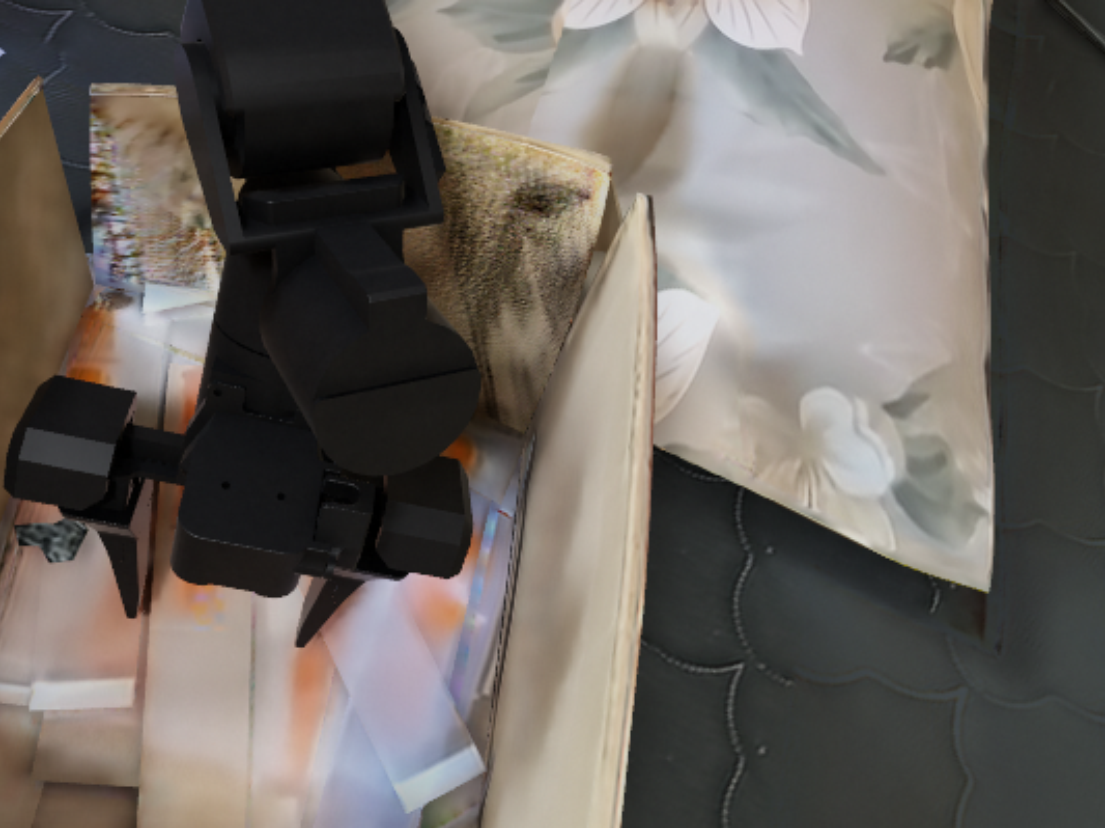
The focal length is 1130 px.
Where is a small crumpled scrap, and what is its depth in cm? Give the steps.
Position in the image: (71, 538)
Endpoints: (20, 545), (84, 538)
Apparent size = √((84 − 20)² + (545 − 538)²) = 64 px
Real size ≈ 2.9 cm
Depth = focal length × real size ÷ apparent size = 1130 × 2.9 ÷ 64 = 51.2 cm
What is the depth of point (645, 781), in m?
0.567
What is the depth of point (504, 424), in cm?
62.8
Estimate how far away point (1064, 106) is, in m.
0.920
